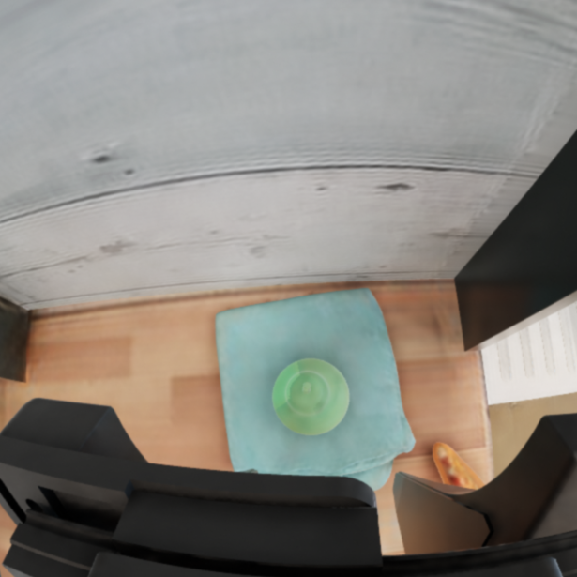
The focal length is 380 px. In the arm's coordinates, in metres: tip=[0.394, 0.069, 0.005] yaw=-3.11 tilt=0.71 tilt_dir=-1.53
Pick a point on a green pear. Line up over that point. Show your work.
Green pear: at (298, 395)
Where the gripper would land: (327, 464)
Offset right in the image ≈ -0.014 m
Offset up in the image ≈ 0.036 m
Image right, in the arm's axes = (cos(yaw), sin(yaw)) = (cos(-3.11), sin(-3.11)) = (-1.000, -0.032)
Image up, in the arm's axes = (-sin(yaw), cos(yaw)) = (0.032, -1.000)
Move = offset right × image right + offset up × image up = -0.014 × (-1.000, -0.032) + 0.036 × (0.032, -1.000) = (0.015, -0.036) m
Target = tip + move = (0.394, 0.069) + (0.015, -0.036) = (0.409, 0.033) m
Length of the move = √(0.015² + (-0.036)²) = 0.039 m
Already lined up (within 0.02 m)? 0.039 ≥ 0.02, so no
